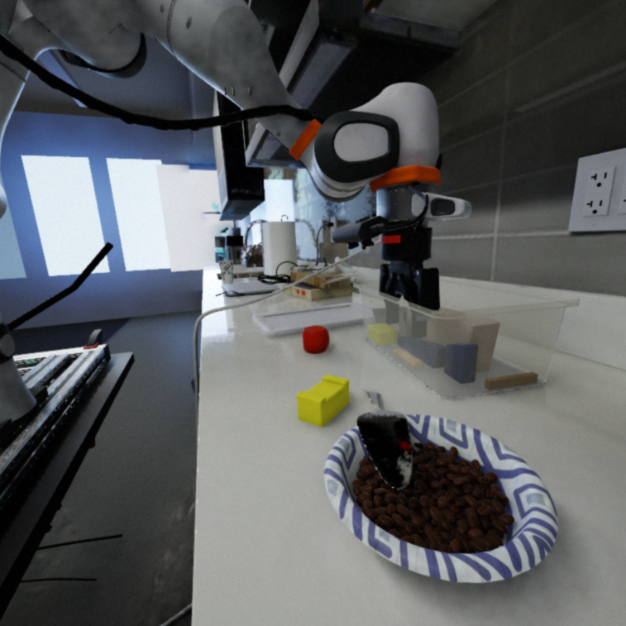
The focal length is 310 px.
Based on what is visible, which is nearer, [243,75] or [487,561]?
[487,561]

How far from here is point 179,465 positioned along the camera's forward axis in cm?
165.8

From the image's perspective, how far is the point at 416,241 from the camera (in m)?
0.442

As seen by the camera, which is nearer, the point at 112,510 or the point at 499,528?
the point at 499,528

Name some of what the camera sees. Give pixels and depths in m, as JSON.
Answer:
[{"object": "clear plastic bin", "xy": [494, 326], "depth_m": 0.375}, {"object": "red rounded block", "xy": [312, 336], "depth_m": 0.571}, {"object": "white cord", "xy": [311, 275], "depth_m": 0.968}, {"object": "spatula", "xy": [387, 451], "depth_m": 0.241}, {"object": "yellow block", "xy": [329, 397], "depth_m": 0.359}, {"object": "bin lid", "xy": [341, 316], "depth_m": 0.833}]

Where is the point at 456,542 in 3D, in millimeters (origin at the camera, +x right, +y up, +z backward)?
(85, -137, -185)

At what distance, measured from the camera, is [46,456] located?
0.480m

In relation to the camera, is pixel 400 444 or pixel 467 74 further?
pixel 467 74

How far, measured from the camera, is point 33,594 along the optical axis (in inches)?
41.92

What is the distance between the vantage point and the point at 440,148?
29.90 inches

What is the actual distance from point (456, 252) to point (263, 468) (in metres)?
0.674

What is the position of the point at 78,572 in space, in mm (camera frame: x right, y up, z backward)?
(-846, -935, -1131)

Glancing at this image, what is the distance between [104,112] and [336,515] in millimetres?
507

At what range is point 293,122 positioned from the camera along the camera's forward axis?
0.500 metres

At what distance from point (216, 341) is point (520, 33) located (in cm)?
82.5

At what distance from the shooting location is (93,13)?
1.217 ft

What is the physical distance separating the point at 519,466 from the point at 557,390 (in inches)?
9.65

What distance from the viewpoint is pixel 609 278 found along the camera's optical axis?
18.59 inches
